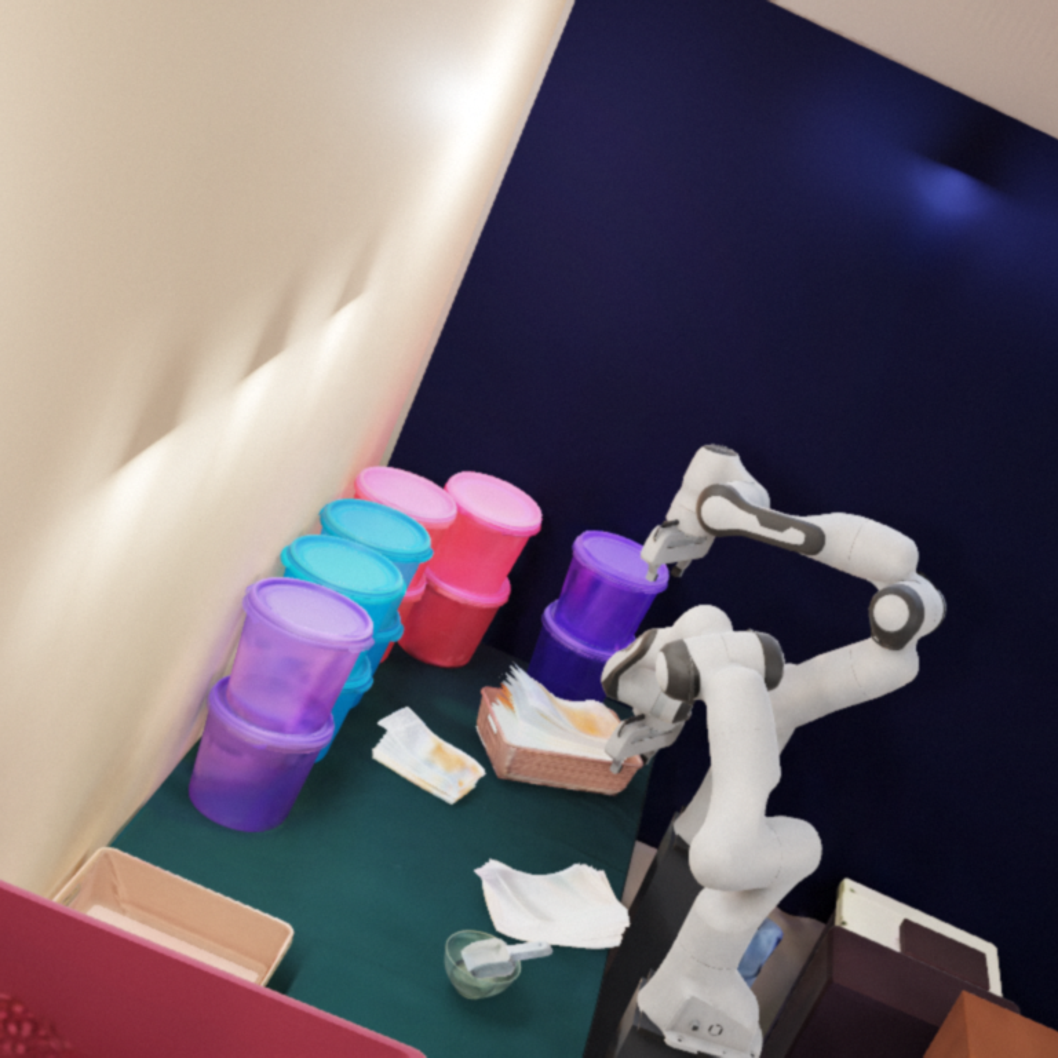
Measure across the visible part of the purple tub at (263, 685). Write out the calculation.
True span: about 18.1 cm
Edge pixels: (238, 645), (340, 693)
Apparent span = sqrt((340 - 238)^2 + (693 - 645)^2) = 113 px
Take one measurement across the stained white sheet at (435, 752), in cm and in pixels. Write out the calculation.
True span: about 19.7 cm
Edge pixels: (389, 715), (470, 781)
Apparent span = sqrt((470 - 389)^2 + (781 - 715)^2) = 104 px
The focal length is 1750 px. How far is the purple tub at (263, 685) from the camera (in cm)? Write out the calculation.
Depth = focal length * true span / apparent span = 1750 * 18.1 / 113 = 280.3 cm
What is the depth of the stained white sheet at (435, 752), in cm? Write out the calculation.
Depth = focal length * true span / apparent span = 1750 * 19.7 / 104 = 331.5 cm
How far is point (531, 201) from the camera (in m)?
3.59
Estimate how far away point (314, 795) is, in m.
3.08
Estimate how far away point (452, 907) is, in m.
2.95
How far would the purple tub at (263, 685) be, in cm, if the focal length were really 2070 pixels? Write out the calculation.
Depth = focal length * true span / apparent span = 2070 * 18.1 / 113 = 331.6 cm
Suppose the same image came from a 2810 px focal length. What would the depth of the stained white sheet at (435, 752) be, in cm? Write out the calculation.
Depth = focal length * true span / apparent span = 2810 * 19.7 / 104 = 532.3 cm
